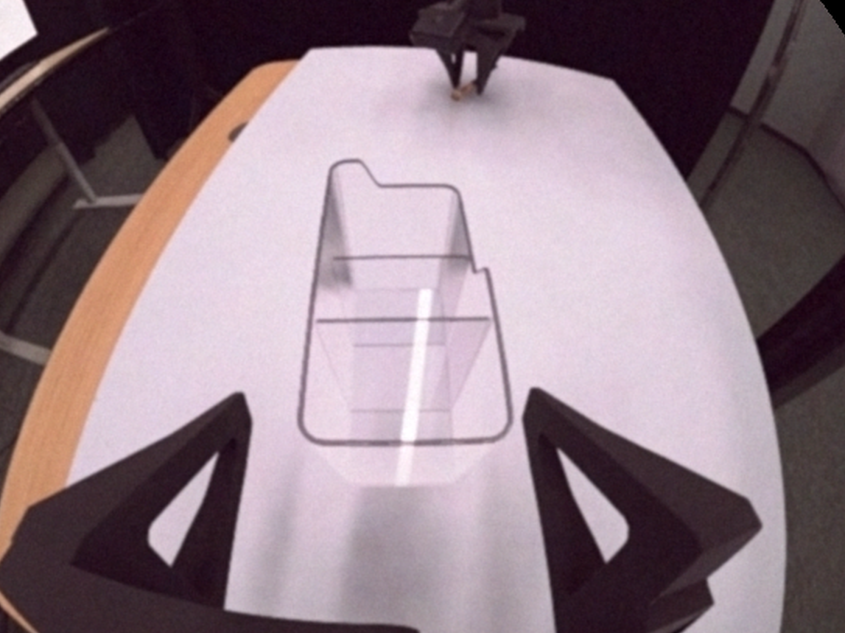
distance camera to the point at column 101, row 360: 26cm
tool tip to the point at column 669, row 335 along axis: 10cm
range to the point at column 613, row 181 from gripper tips: 34cm
